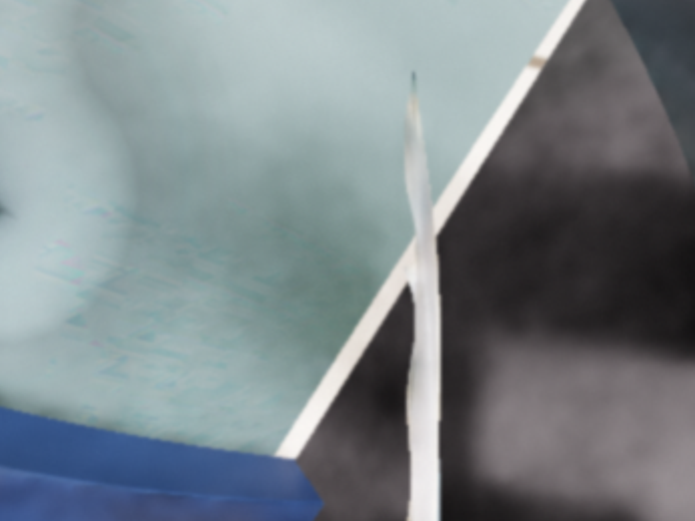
The estimated depth of point <667, 519> from the camera is 125 millimetres.
When point <181, 447> and point <61, 491> are compared by camera distance, the farther is point <181, 447>.
As the crow flies, point <667, 519> to point <167, 247> is 193 millimetres.
The vector from point <153, 363> to point <181, 447> has a length of 38 millimetres.
